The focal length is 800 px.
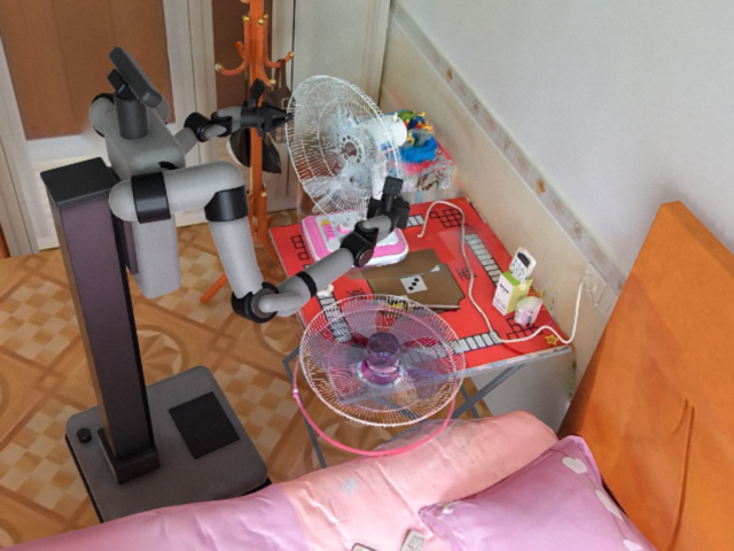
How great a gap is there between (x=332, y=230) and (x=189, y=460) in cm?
79.7

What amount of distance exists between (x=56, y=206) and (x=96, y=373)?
543 mm

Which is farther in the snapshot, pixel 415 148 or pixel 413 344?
pixel 415 148

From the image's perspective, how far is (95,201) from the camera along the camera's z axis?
1.609 m

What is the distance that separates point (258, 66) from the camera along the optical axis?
2477 millimetres

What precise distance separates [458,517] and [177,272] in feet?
2.805

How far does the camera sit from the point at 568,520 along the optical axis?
1.780 metres

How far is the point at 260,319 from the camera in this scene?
1659 mm

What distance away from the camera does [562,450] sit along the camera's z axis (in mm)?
1955

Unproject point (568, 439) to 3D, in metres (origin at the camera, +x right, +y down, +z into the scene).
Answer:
(0.505, 0.410, 2.001)

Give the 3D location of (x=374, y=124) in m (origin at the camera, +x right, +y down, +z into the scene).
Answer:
(0.020, -0.404, 2.132)

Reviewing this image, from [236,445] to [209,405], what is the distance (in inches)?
6.60

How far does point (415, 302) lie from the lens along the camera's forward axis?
2189 mm

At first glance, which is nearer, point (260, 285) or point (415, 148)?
point (260, 285)

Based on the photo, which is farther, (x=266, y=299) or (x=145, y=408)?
(x=145, y=408)

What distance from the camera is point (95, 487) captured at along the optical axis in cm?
226.8

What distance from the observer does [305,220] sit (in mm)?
2418
